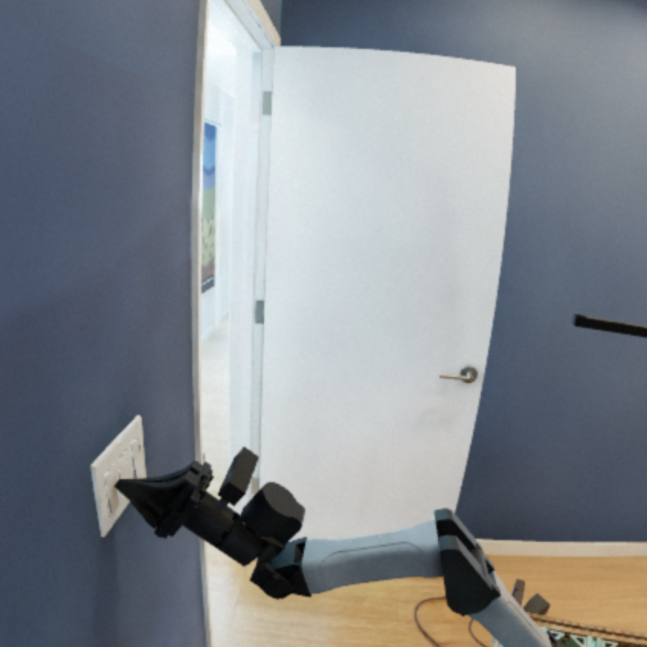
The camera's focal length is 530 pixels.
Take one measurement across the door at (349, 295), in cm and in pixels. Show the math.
True span ≈ 80.5 cm
Endpoints: (265, 292), (495, 301)
Apparent span = sqrt((495 - 265)^2 + (301 - 292)^2) = 230 px
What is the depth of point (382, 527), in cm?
210.1
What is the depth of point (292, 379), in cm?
192.2
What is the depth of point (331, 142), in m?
1.598
